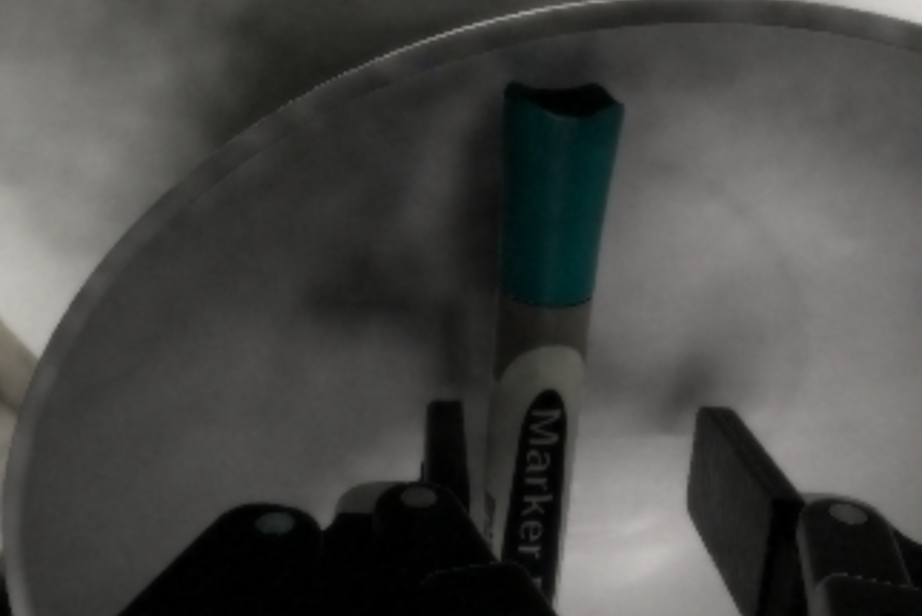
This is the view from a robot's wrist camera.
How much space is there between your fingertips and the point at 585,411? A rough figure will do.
about 2 centimeters

